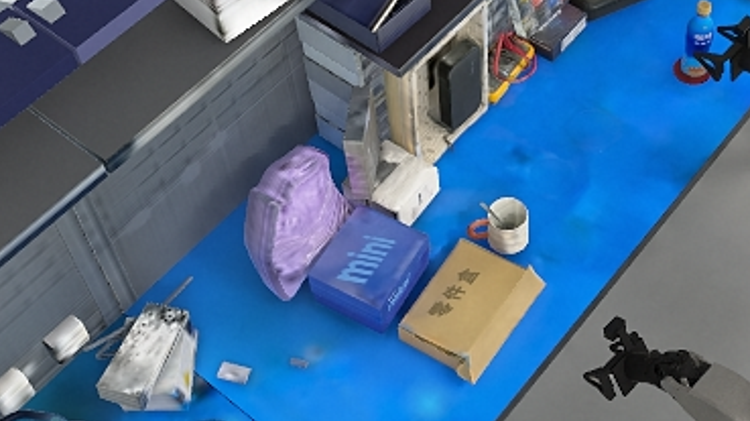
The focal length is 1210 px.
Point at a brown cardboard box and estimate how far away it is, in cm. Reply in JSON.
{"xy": [454, 322], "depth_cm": 230.7}
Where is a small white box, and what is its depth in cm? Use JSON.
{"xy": [397, 204], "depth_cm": 246.0}
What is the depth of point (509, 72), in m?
2.735
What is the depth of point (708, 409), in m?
2.196
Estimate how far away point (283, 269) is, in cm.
235.1
